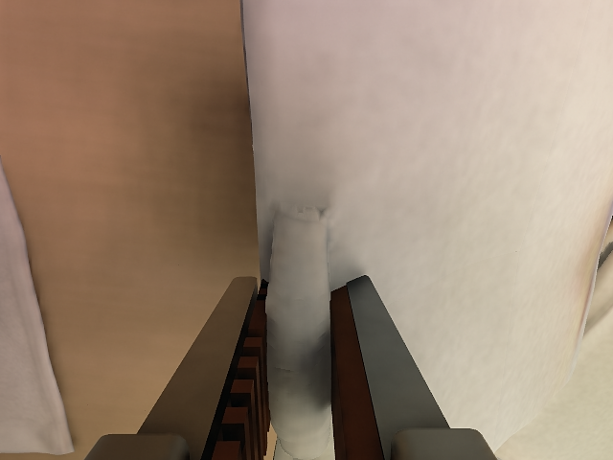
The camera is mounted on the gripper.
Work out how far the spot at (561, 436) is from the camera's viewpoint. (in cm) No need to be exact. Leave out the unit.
20

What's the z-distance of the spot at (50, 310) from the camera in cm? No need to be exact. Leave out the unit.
21

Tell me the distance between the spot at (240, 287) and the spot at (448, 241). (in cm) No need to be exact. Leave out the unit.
4

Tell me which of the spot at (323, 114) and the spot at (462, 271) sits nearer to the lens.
spot at (323, 114)

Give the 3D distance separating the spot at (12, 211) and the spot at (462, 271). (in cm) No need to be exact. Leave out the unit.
20

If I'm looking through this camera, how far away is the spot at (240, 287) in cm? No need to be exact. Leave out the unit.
6

